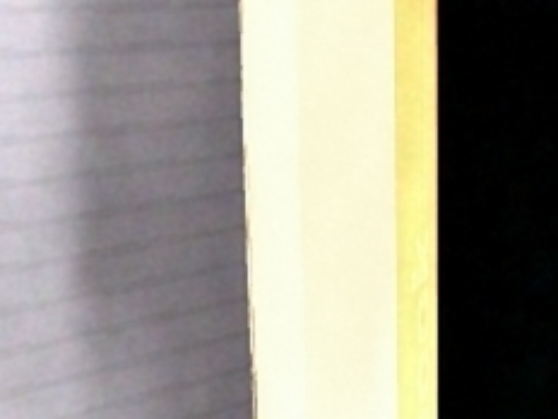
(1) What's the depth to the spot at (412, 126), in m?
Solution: 0.295 metres
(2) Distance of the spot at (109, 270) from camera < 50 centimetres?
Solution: yes
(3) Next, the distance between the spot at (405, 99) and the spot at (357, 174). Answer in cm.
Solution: 3.4 centimetres
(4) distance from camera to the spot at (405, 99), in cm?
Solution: 28.8 centimetres
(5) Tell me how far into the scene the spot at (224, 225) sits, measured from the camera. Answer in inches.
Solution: 11.4 inches
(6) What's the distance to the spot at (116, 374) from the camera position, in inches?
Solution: 10.8 inches
